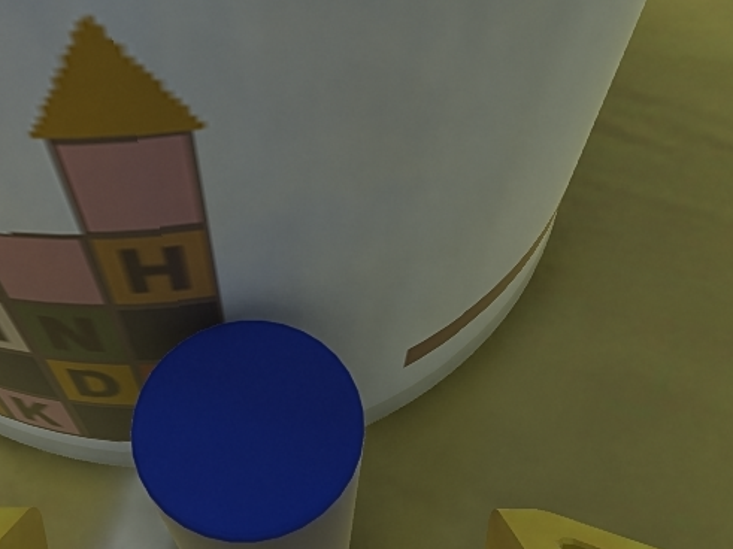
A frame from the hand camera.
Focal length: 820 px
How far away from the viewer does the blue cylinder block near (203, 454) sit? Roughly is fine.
0.10 meters
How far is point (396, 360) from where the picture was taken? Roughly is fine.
0.14 meters
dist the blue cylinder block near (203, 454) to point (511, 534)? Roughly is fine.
0.04 meters
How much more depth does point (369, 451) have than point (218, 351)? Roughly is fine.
0.06 meters
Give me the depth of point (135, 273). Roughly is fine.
0.10 meters
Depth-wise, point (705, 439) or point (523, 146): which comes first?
Point (523, 146)
